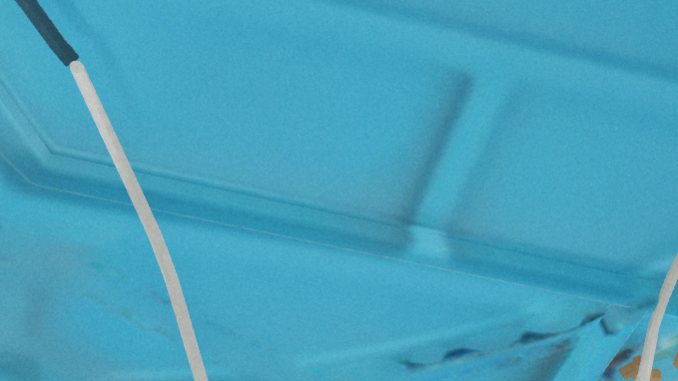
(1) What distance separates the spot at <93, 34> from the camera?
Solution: 11.7 cm
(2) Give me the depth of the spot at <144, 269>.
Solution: 14.2 cm
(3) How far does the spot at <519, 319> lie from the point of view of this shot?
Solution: 15.4 cm
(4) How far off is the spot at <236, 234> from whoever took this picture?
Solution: 13.9 cm
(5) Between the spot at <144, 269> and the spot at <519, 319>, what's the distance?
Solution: 6.2 cm
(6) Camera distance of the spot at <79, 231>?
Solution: 13.6 cm
